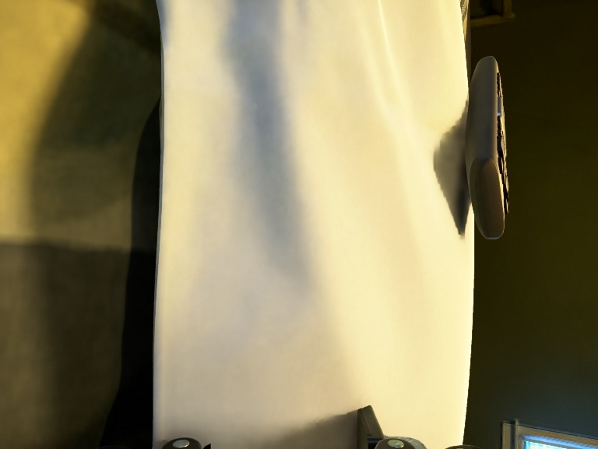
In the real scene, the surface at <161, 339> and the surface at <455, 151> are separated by 0.21 m, point to point.
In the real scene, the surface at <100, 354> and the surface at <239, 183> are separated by 0.08 m, point to point.
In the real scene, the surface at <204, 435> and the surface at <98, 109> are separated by 0.11 m, point to point.
